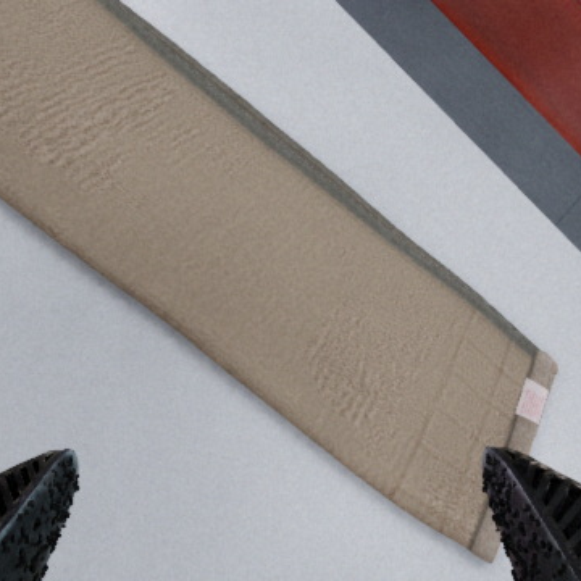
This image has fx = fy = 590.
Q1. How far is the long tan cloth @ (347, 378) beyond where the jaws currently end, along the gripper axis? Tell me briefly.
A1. Around 16.2 cm to go.

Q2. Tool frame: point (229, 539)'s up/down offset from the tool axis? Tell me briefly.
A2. 16.1 cm down in the tool frame.

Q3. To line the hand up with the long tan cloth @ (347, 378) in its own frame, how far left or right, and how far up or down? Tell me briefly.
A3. You'd move 3.2 cm to the right and 12.8 cm down.

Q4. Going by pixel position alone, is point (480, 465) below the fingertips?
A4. Yes.

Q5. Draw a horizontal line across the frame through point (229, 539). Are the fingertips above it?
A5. Yes.

